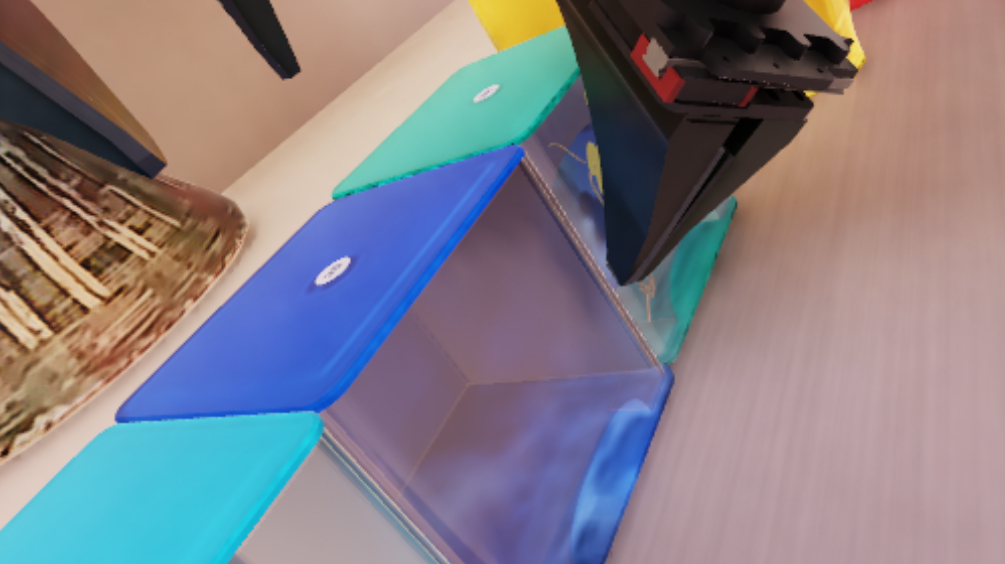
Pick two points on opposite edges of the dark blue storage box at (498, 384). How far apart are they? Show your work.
Real span ≈ 16.3 cm
Edge pixels: (270, 257), (642, 465)
Apparent span = √((642 − 270)² + (465 − 257)²) = 426 px
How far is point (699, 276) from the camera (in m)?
0.357
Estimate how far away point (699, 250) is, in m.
0.375
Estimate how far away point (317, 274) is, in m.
0.266
